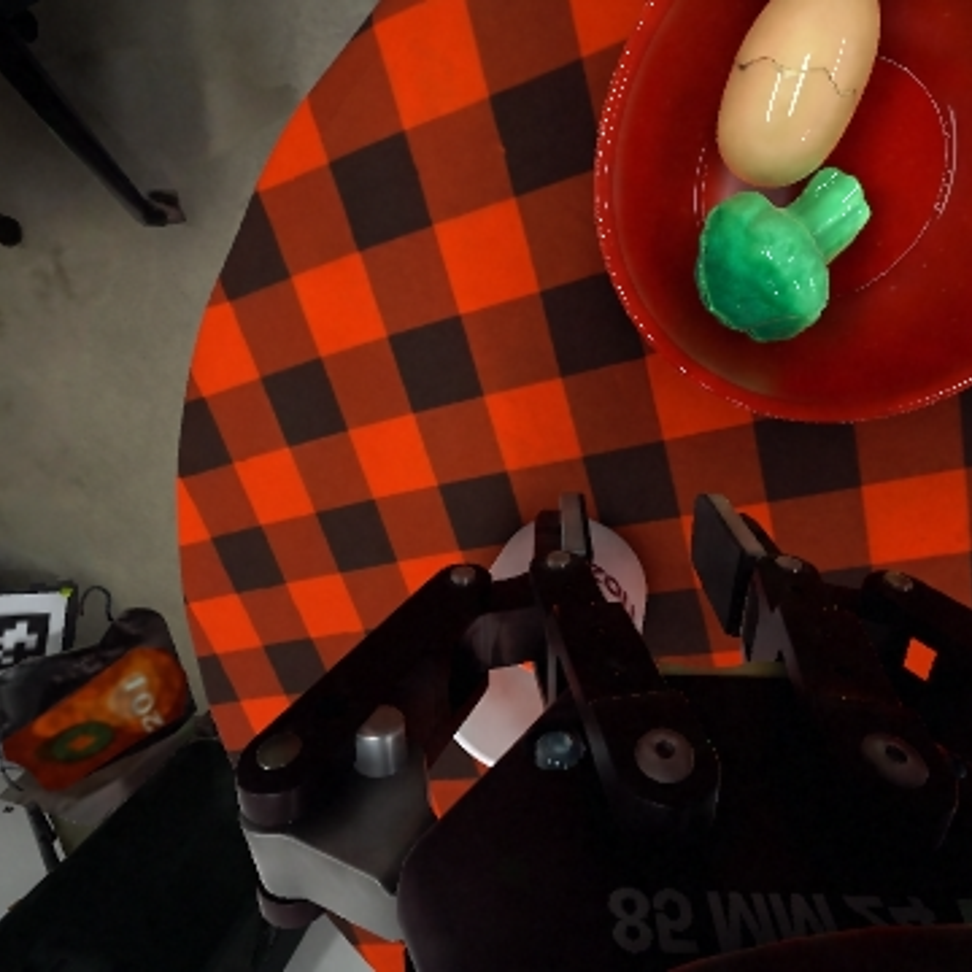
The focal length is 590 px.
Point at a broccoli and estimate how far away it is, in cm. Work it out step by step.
Pixel: (773, 303)
Edges: (712, 212), (825, 267)
Span in pixels = sqrt((825 - 712)**2 + (267 - 212)**2) = 126 px
Real span ~ 4.4 cm
Distance = focal length * real span / span in pixels = 590 * 4.4 / 126 = 20.6 cm
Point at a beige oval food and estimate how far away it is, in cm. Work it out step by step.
Pixel: (787, 36)
Edges: (759, 15), (874, 55)
Span in pixels = sqrt((874 - 759)**2 + (55 - 15)**2) = 122 px
Real span ~ 3.9 cm
Distance = focal length * real span / span in pixels = 590 * 3.9 / 122 = 18.9 cm
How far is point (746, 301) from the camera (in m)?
0.216
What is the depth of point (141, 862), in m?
1.174
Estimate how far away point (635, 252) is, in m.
0.222
